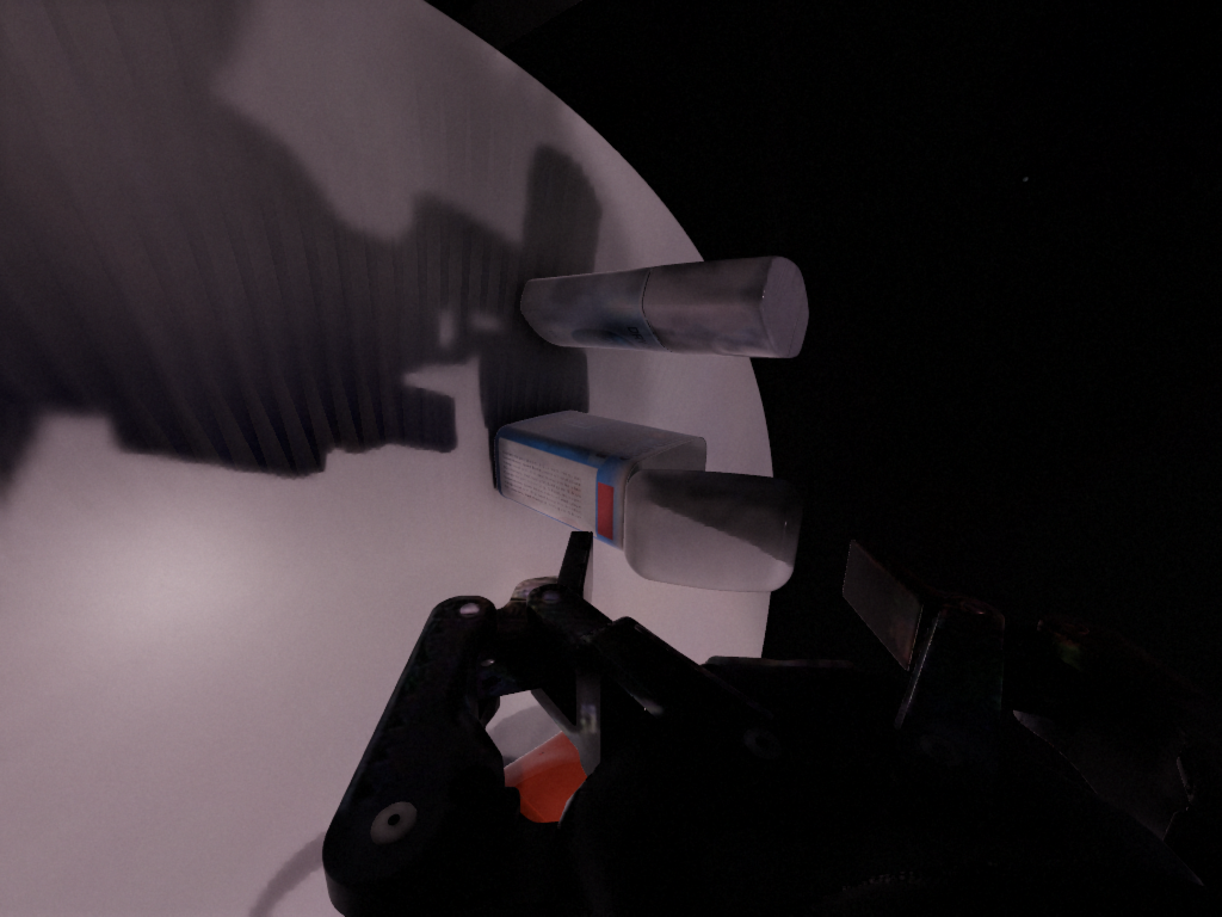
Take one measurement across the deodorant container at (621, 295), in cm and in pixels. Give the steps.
True span: about 3.4 cm
Edges: (591, 273), (598, 347)
Apparent span = sqrt((598 - 591)^2 + (347 - 273)^2) = 74 px
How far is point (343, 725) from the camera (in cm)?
18.9
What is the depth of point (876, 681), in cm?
8.7
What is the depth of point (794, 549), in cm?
15.2
